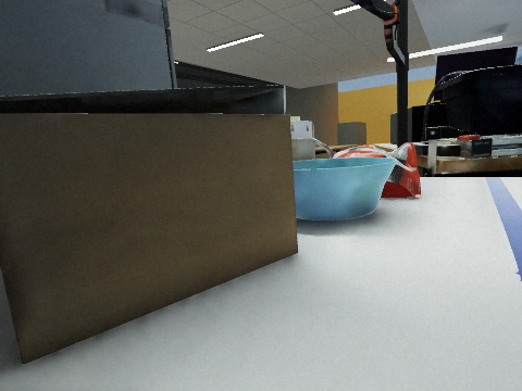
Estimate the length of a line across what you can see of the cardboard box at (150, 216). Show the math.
Real size ≈ 13.5 cm
Edge pixels: (121, 91), (171, 304)
Apparent size = √((171 - 121)² + (304 - 91)²) = 219 px
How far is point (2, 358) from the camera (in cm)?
15.6
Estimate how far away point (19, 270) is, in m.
0.145
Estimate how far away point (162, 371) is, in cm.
13.9
